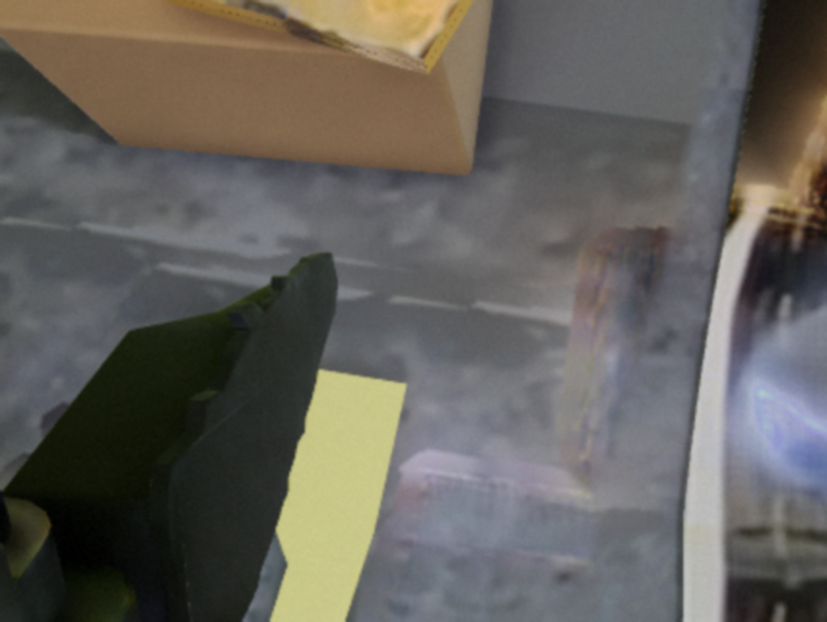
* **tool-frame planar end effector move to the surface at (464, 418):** left: 3.4 centimetres; down: 11.5 centimetres
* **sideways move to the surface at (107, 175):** left: 14.9 centimetres
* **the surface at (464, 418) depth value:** 32.0 centimetres
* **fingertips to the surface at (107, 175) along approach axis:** 19.5 centimetres
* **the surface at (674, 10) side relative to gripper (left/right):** right
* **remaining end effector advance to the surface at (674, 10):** 22.7 centimetres
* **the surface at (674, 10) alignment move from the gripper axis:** right: 2.7 centimetres; down: 1.2 centimetres
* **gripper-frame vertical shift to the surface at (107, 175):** down: 5.9 centimetres
